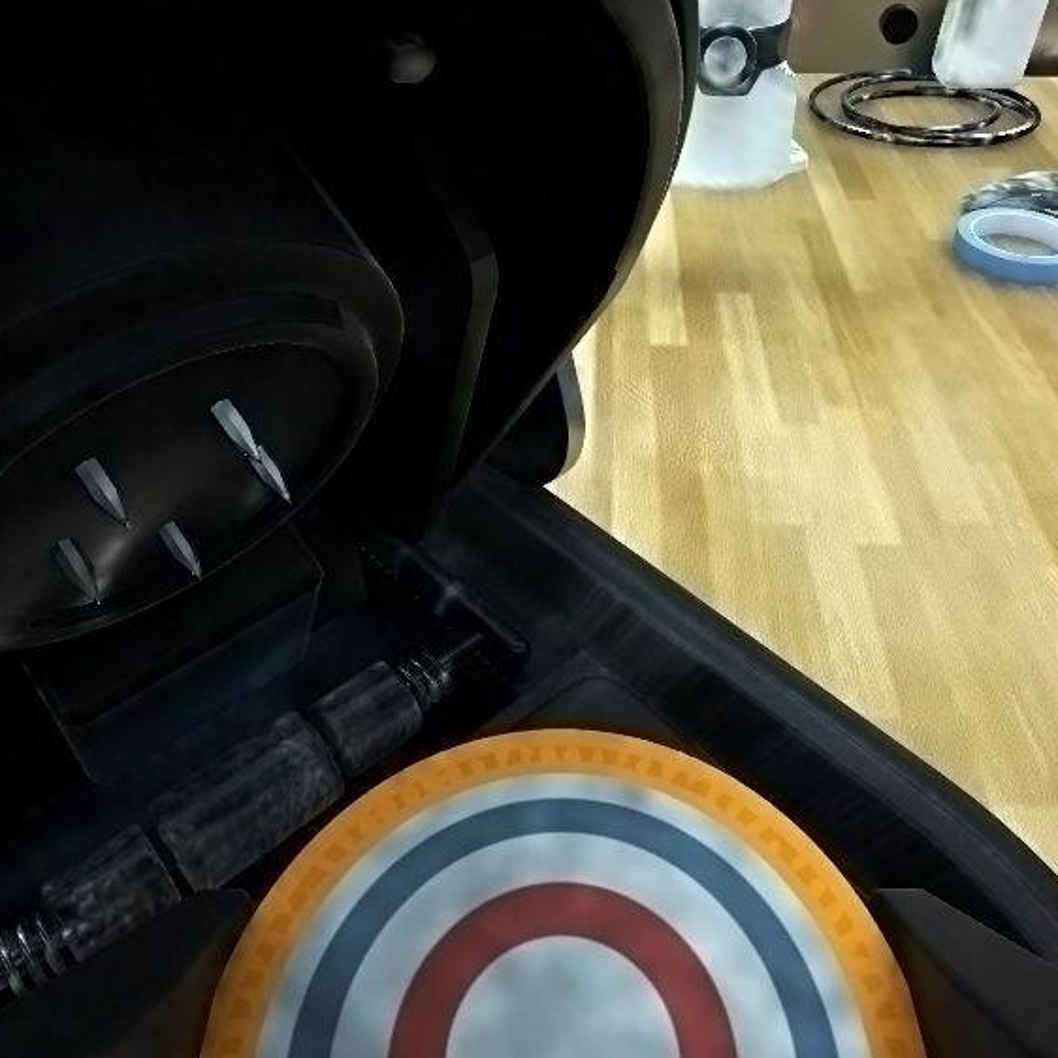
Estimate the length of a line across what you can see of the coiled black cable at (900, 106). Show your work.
True size ≈ 23.4 cm
Edges: (811, 91), (1035, 129)
Apparent size = √((1035 − 811)² + (129 − 91)²) = 227 px
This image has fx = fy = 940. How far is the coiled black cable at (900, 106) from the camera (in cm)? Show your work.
Depth = focal length × true size / apparent size = 940 × 23.4 / 227 = 96.9 cm
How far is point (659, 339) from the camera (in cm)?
68.0
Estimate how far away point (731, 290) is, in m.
0.734
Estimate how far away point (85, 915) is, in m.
0.101
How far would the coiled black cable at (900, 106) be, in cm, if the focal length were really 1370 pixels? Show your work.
Depth = focal length × true size / apparent size = 1370 × 23.4 / 227 = 141.2 cm
